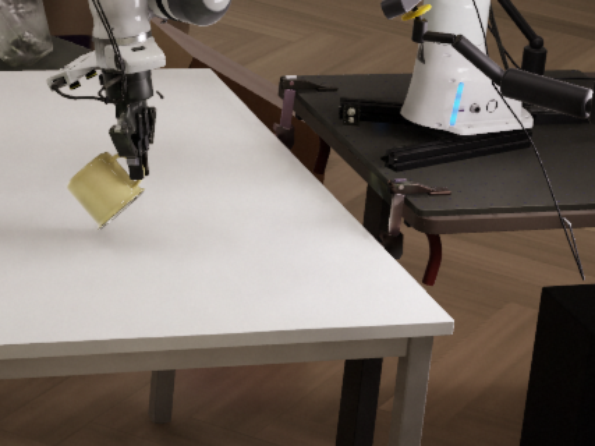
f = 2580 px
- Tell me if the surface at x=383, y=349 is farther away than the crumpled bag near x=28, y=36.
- No.
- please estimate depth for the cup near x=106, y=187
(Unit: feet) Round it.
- 13 feet.
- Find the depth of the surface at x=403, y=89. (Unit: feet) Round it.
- 15 feet.
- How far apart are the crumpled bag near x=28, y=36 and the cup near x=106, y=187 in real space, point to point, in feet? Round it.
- 6 feet.
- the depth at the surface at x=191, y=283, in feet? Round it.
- 13 feet.
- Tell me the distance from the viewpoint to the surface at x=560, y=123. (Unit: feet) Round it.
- 15 feet.
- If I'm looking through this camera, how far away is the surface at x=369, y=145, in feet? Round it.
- 14 feet.
